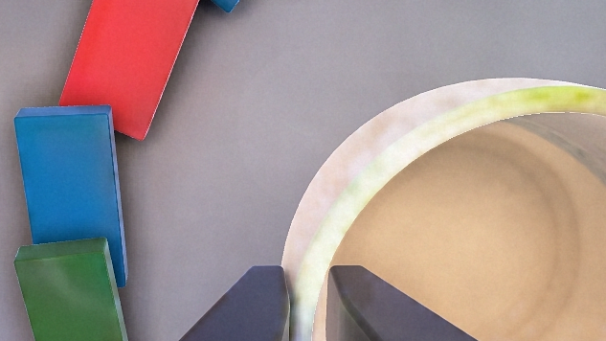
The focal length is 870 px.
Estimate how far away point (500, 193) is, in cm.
13.8
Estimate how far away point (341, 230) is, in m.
0.095
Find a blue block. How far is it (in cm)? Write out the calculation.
Position in the image: (86, 148)
Opposite edges: (26, 202), (120, 192)
Apparent span = √((120 − 26)² + (202 − 192)²) = 95 px
Real span ≈ 2.2 cm
Depth = focal length × real span ÷ apparent span = 870 × 2.2 ÷ 95 = 20.1 cm
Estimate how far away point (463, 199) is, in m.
0.138
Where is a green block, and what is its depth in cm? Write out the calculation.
Position in the image: (56, 280)
Opposite edges: (32, 331), (122, 313)
Apparent span = √((122 − 32)² + (331 − 313)²) = 92 px
Real span ≈ 2.2 cm
Depth = focal length × real span ÷ apparent span = 870 × 2.2 ÷ 92 = 20.8 cm
